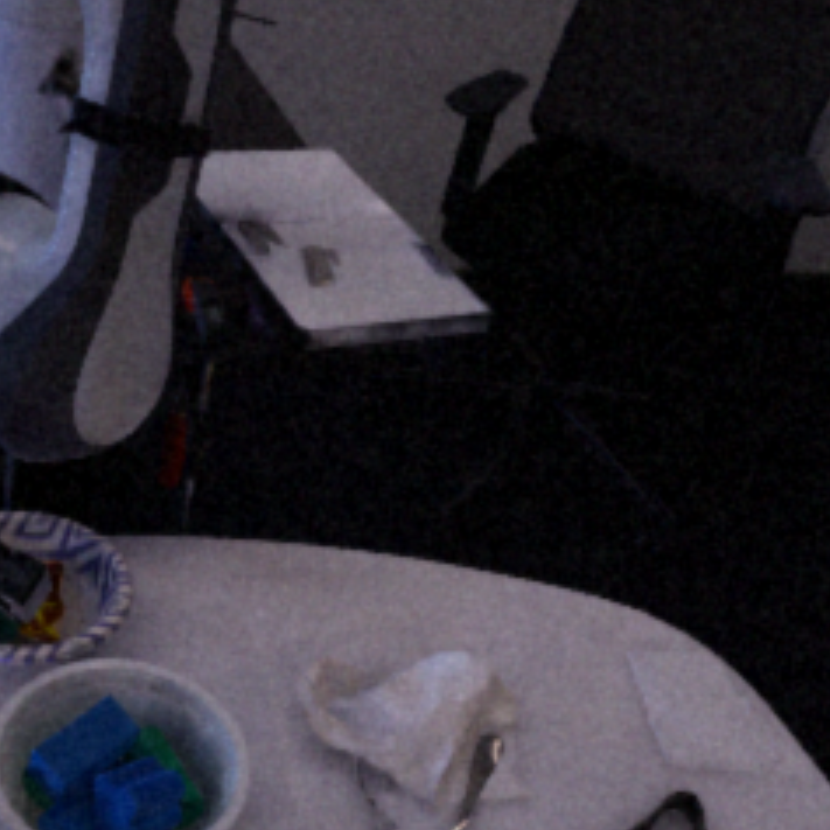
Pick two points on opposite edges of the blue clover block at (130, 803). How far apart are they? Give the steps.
Real size ≈ 5.6 cm
Endpoints: (91, 821), (181, 781)
Size in pixels = √((181 - 91)² + (821 - 781)²) = 98 px
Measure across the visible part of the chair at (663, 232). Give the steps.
Real size ≈ 59.5 cm
Endpoints: (451, 172), (784, 267)
Size in pixels = √((784 - 451)² + (267 - 172)²) = 346 px
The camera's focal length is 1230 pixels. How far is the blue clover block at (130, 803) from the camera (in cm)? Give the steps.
Distance = focal length · real size / size in pixels = 1230 · 5.6 / 98 = 70.3 cm
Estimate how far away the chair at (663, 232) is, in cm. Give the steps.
Distance = focal length · real size / size in pixels = 1230 · 59.5 / 346 = 211.5 cm
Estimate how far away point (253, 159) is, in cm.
113.9
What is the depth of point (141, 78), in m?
0.469
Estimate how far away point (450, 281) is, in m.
1.017
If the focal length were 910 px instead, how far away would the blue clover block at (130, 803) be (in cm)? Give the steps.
Distance = focal length · real size / size in pixels = 910 · 5.6 / 98 = 52.0 cm
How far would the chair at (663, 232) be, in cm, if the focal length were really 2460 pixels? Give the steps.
Distance = focal length · real size / size in pixels = 2460 · 59.5 / 346 = 423.0 cm
